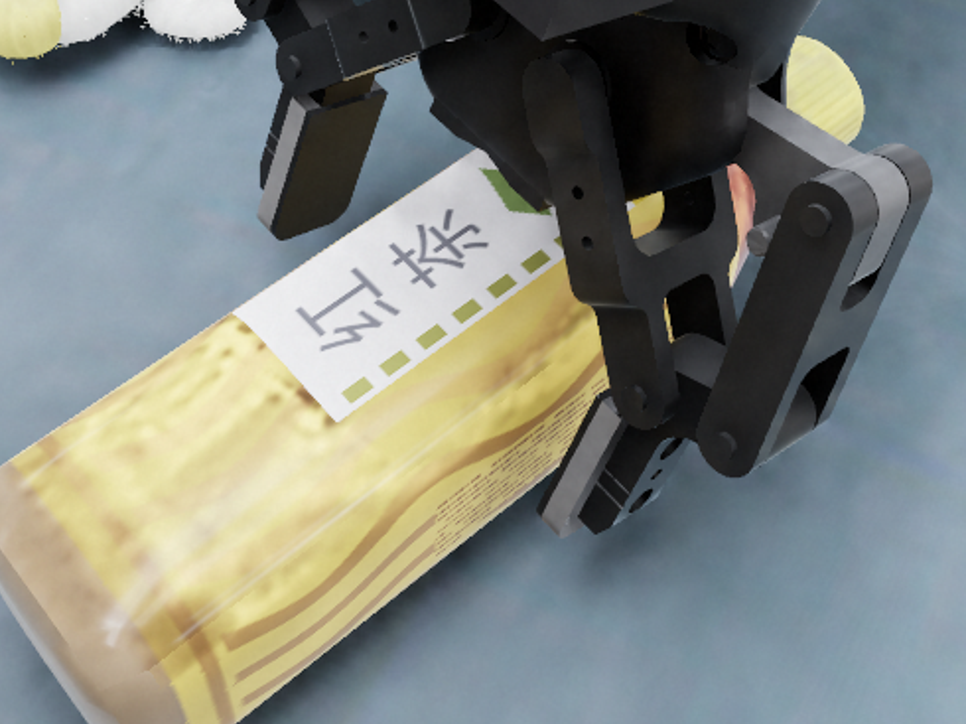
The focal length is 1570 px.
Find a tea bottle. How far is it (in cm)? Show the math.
Pixel: (411, 440)
Edges: (221, 317), (402, 589)
Span in the image = √((402 - 221)² + (589 - 317)²) = 327 px
True span ≈ 6.5 cm
Distance = focal length × true span / span in the image = 1570 × 6.5 / 327 = 31.2 cm
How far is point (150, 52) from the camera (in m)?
0.425
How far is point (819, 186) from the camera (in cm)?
23.8
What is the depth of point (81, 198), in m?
0.395
